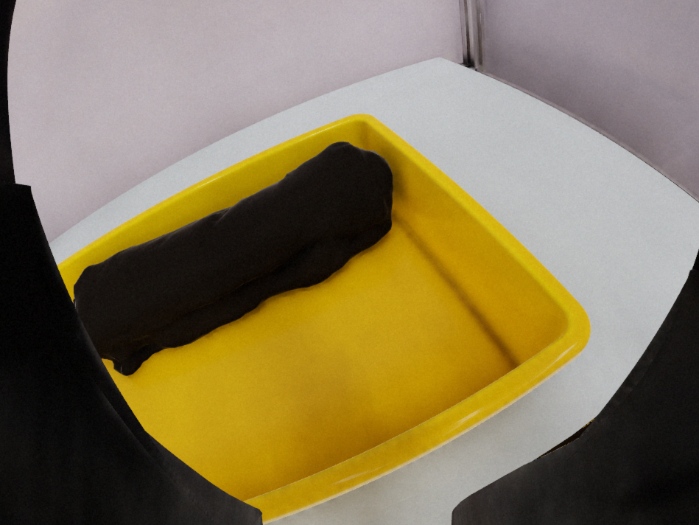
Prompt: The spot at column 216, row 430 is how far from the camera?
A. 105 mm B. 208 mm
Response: B. 208 mm

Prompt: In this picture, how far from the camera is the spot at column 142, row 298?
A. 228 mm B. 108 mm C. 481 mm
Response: A. 228 mm

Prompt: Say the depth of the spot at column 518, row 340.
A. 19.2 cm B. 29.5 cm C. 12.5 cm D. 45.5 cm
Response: A. 19.2 cm

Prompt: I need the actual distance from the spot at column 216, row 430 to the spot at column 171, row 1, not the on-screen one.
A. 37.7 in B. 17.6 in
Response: B. 17.6 in

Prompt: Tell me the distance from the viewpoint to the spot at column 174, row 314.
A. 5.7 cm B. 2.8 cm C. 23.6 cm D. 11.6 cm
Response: C. 23.6 cm

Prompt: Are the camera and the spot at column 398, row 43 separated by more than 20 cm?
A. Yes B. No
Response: A. Yes

